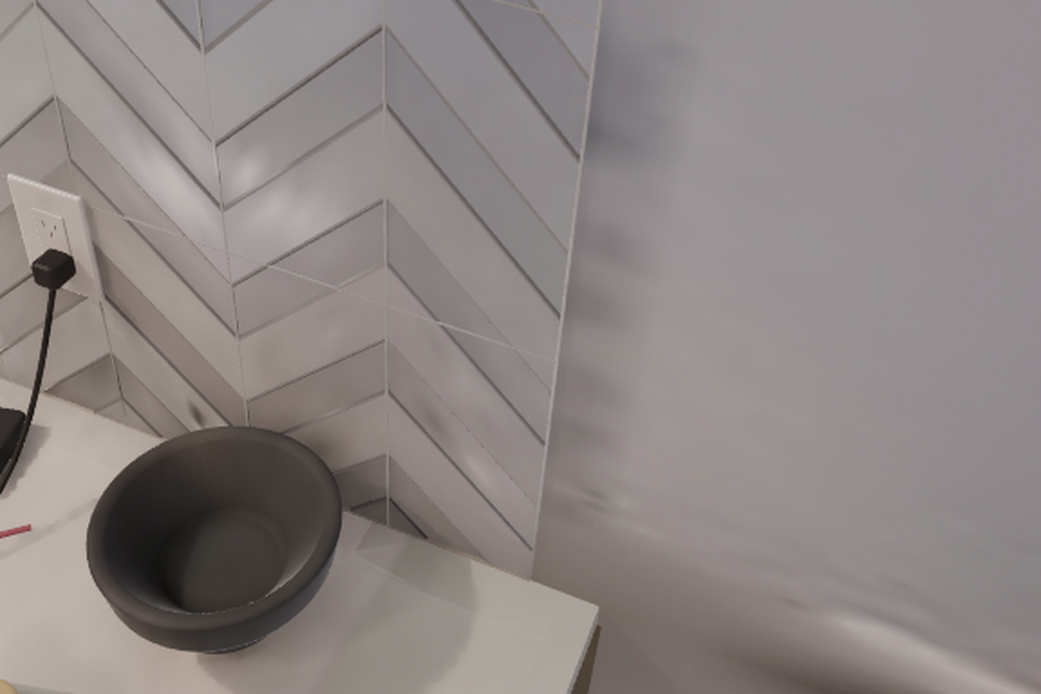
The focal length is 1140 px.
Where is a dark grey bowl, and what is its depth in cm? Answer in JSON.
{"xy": [196, 537], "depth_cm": 102.2}
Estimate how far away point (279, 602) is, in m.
0.908
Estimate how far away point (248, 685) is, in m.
0.971
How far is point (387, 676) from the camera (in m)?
0.990
